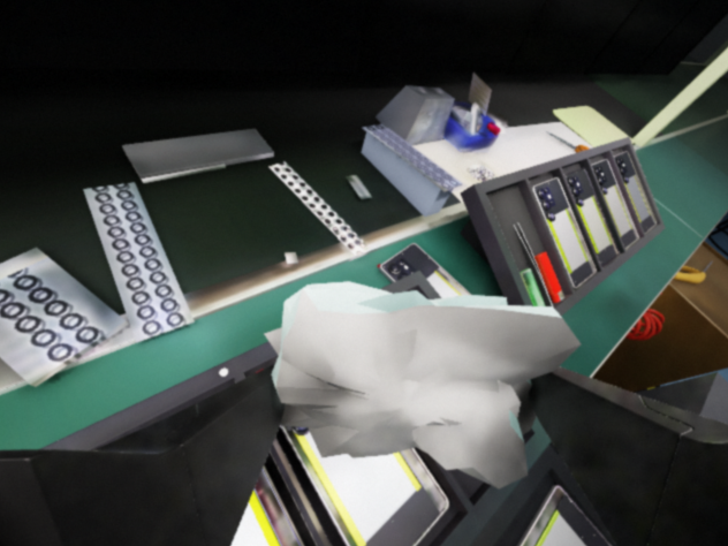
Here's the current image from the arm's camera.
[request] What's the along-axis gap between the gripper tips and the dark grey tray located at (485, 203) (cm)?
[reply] 29.5 cm along the approach axis.
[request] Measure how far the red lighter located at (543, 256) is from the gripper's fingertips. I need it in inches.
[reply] The fingertips are 15.4 in from the red lighter located at (543, 256).
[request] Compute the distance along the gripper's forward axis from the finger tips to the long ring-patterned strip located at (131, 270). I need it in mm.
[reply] That'd be 193 mm.
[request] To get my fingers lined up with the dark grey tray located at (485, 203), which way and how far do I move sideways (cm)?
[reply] 12.8 cm right, more or less.
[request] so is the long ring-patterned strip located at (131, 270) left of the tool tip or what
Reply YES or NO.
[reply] YES
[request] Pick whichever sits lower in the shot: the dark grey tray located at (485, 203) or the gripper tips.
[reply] The gripper tips are lower in the shot.
